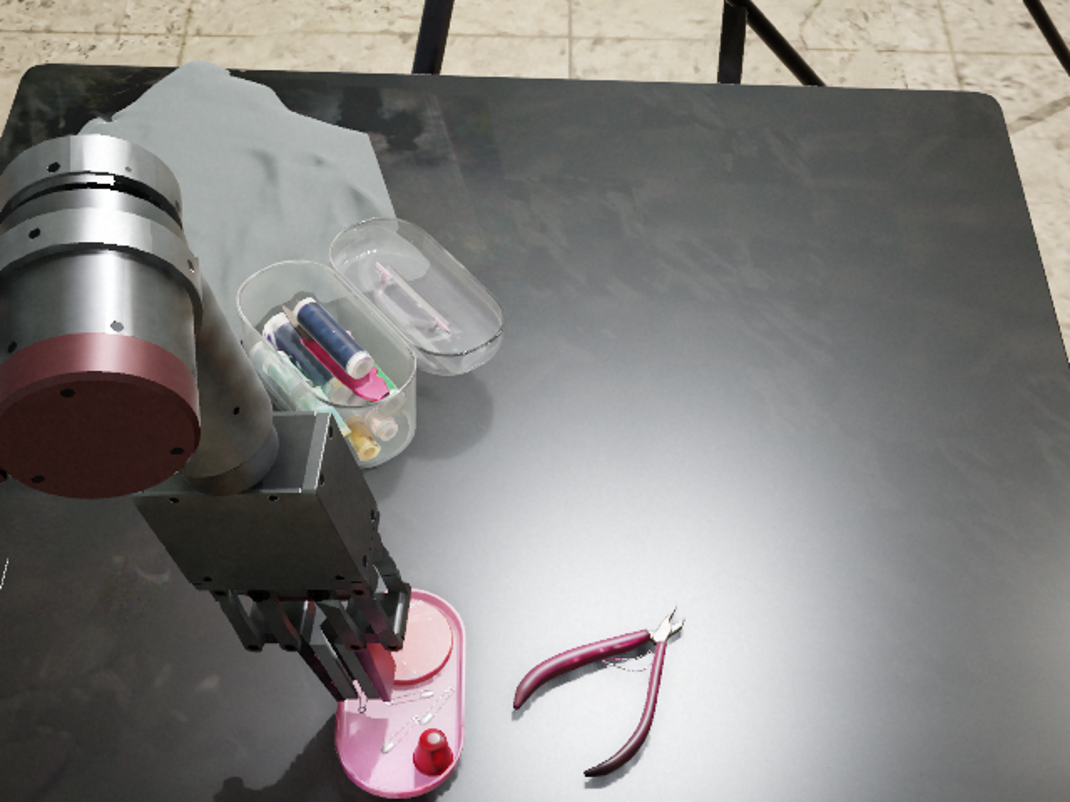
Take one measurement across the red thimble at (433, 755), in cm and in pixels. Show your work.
Actual size ≈ 2.5 cm
Opposite edges: (433, 728), (433, 776)
Size in pixels = 776 - 728 = 48 px
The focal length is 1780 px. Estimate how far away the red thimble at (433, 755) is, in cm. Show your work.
Distance from the camera = focal length * actual size / size in pixels = 1780 * 2.5 / 48 = 92.7 cm
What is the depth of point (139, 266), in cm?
56.4
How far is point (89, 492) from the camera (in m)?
0.57
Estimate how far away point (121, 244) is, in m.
0.56
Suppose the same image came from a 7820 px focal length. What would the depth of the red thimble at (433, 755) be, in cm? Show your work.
Distance from the camera = focal length * actual size / size in pixels = 7820 * 2.5 / 48 = 407.3 cm
